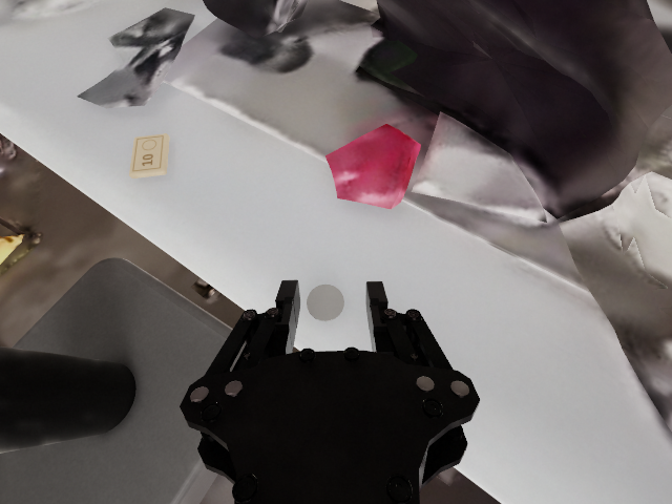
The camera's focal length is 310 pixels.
Tell me the distance between the camera and the beige rectangular slip at (145, 152).
(A) 33.4 cm
(B) 11.4 cm
(C) 16.3 cm
(D) 23.3 cm
D
please estimate depth for the grey disc at (319, 302)
(A) 19.0 cm
(B) 91.6 cm
(C) 8.6 cm
(D) 41.7 cm
A
Next, the distance between the beige rectangular slip at (145, 152) and the grey disc at (319, 302).
(A) 8.0 cm
(B) 3.7 cm
(C) 38.0 cm
(D) 17.5 cm
D
Which one is deeper in the image, pixel (33, 408) or pixel (520, 13)?
(A) pixel (33, 408)
(B) pixel (520, 13)
A
How far is it from pixel (520, 13) over to pixel (390, 315)?
(A) 15.6 cm
(B) 7.6 cm
A
depth of pixel (390, 315)
(A) 28.6 cm
(B) 6.1 cm
(C) 13.2 cm
C
